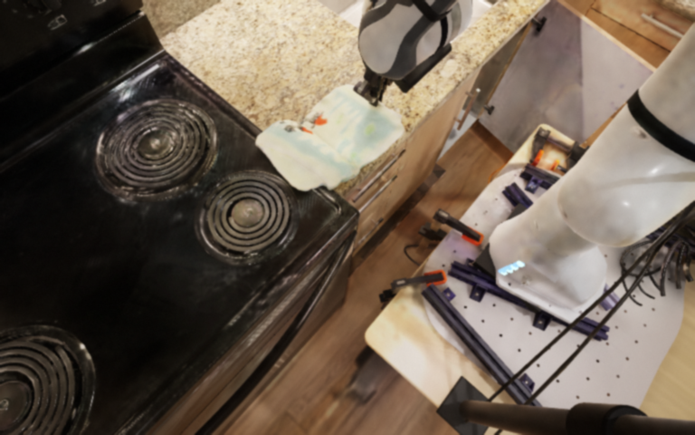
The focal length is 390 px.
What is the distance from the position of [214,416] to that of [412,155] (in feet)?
2.791

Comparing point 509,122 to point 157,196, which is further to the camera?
point 509,122

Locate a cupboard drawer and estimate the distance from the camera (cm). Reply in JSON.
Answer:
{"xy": [370, 224], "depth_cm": 136.9}

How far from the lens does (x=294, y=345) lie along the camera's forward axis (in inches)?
47.18

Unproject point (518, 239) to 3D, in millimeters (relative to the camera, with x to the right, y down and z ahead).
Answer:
(297, 38, 669)

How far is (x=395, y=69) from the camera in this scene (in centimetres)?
53.5

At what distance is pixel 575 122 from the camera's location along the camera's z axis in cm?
141.0

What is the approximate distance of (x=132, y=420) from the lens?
0.560 m

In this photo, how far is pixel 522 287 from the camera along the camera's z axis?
2.375 ft

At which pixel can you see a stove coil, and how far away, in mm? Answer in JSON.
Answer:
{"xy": [10, 394], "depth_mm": 563}

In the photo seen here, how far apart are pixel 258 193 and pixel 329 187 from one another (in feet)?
0.472

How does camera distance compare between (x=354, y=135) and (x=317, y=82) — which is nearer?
(x=354, y=135)

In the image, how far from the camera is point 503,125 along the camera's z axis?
5.589 feet

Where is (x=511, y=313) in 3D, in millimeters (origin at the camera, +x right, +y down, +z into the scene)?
(318, 185, 748)

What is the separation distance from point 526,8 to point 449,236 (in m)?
0.691

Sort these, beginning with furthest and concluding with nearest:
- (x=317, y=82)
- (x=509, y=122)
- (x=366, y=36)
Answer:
(x=509, y=122)
(x=317, y=82)
(x=366, y=36)

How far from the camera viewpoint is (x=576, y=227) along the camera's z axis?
17.11 inches

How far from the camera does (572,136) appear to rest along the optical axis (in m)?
1.454

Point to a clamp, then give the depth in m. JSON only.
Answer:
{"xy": [573, 150], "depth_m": 0.892}

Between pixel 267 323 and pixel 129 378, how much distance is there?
22.7 centimetres
